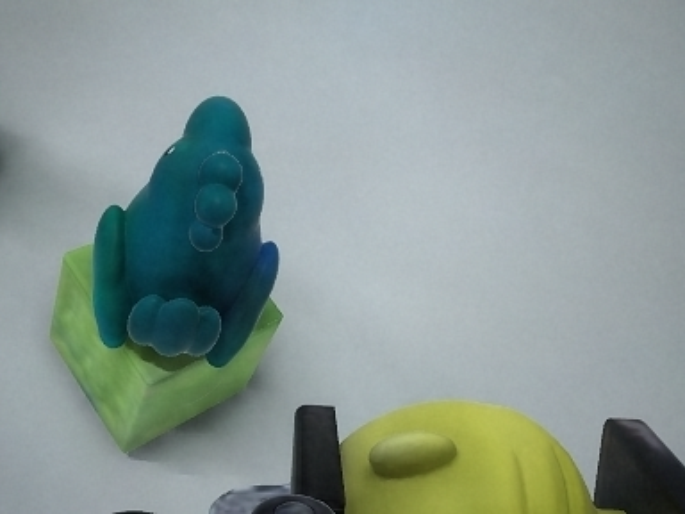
With respect to the gripper tips, the lateral displacement of the teal toy at pixel (206, 213) is 5.4 cm left.
The teal toy at pixel (206, 213) is at a depth of 24.4 cm.
